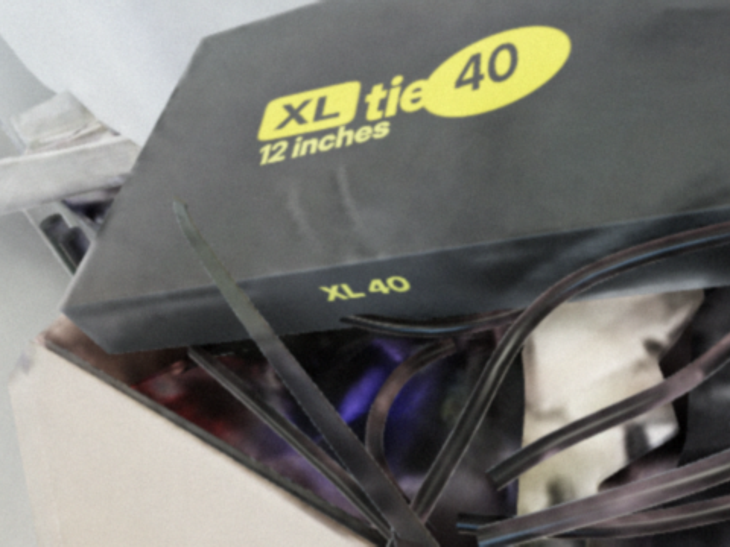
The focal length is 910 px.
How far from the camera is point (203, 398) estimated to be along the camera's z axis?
1.246 feet

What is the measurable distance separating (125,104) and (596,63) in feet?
1.50

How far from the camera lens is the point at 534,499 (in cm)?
24.8

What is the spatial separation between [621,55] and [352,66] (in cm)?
10.7

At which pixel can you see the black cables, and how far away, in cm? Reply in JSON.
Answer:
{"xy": [561, 521], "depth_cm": 17.4}

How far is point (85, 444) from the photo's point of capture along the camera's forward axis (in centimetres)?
35.3

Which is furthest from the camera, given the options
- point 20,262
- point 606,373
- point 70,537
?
point 20,262

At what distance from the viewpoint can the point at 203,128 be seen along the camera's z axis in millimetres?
359

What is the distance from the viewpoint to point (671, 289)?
0.24 meters

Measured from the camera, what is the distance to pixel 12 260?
1.08 m

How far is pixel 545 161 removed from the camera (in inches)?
9.94

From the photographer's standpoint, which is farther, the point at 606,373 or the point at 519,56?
the point at 519,56

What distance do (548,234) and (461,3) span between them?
12.9 cm

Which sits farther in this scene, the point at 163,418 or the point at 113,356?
the point at 113,356

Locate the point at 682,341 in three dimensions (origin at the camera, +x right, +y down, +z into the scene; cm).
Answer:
(10.8, 2.3, 30.9)

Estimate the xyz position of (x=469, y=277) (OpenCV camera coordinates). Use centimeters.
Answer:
(2.9, 0.1, 25.6)

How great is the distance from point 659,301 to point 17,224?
3.119 feet

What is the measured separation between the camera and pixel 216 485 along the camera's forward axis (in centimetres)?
29.1
